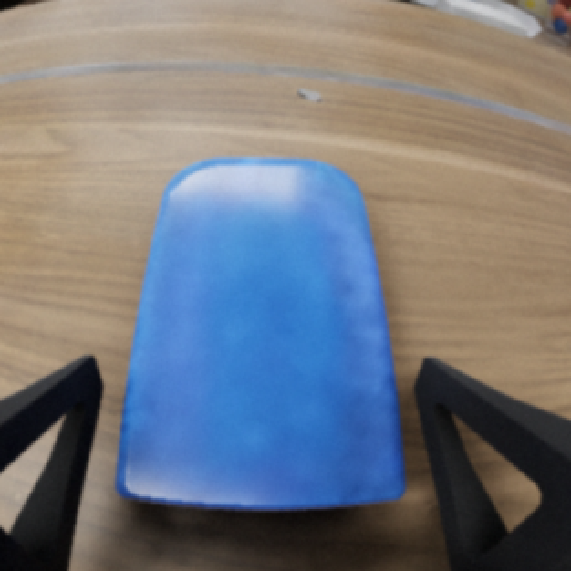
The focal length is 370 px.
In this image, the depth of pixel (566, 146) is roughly 9.0 inches.
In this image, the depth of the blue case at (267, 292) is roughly 4.7 inches.
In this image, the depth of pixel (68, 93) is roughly 8.5 inches.
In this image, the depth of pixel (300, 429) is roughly 3.9 inches.
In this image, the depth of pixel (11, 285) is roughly 5.5 inches.
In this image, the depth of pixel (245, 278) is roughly 4.8 inches.
